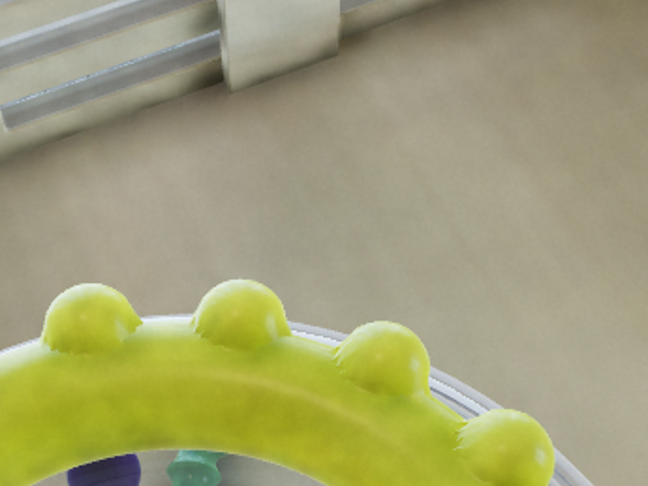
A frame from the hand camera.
(1) Can you tell how far the yellow-green ring near (68,404) is from the camera? No need to be exact. Spell it out.
Solution: Eleven centimetres
(2) How far away from the viewer does the point at (226,2) sit? No need to be exact. Spell it out.
Solution: Thirty-three centimetres
(3) Tell me if the point at (310,211) is beyond 70 centimetres from the camera. Answer yes or no.
Solution: No
(4) How big is the depth gap between the point at (138,197) and the point at (515,455)? No need to be exact. Spell it out.
Solution: Twenty-four centimetres
(5) Is the point at (286,404) further back in the scene than the point at (322,252)? Answer yes or no.
Solution: No
(6) Please give distance of the point at (310,211) from the yellow-green ring near (68,404). No need to be exact. Spell it out.
Solution: Twenty-three centimetres
(7) How far off is the point at (277,261) from whoever took this picture? No need to be exact. Spell it out.
Solution: Thirty-three centimetres
(8) How far does the point at (322,252) sit from the point at (277,261)? No need to be exact. Spell it out.
Solution: One centimetre
